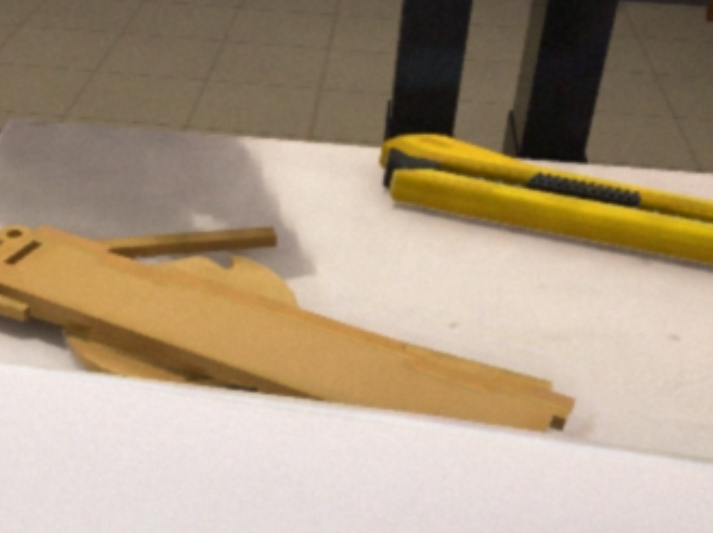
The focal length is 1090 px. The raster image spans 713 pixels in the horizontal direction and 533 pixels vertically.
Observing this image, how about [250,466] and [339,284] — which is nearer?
[250,466]

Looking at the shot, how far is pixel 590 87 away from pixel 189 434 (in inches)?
25.92

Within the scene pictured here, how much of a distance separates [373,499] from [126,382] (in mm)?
46

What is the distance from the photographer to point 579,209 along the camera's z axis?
0.948ft

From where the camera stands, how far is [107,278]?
24.1 centimetres

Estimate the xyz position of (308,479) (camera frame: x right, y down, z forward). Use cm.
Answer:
(-0.7, 3.1, 15.8)

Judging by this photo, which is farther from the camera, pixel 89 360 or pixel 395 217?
pixel 395 217

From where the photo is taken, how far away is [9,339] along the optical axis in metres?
0.235

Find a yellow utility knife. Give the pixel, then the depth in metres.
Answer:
(475, 170), 0.306 metres

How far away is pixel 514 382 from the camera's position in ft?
0.728

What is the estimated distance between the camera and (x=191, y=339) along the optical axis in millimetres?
224

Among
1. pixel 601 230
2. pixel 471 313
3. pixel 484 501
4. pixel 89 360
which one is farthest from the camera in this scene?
pixel 601 230

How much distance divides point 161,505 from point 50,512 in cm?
1.5

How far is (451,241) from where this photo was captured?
288mm

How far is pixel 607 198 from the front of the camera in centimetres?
29.5

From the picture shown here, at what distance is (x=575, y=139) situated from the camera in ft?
2.620

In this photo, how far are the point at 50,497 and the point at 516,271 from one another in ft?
0.512

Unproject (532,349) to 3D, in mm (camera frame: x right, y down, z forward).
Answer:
(39, 19, 249)
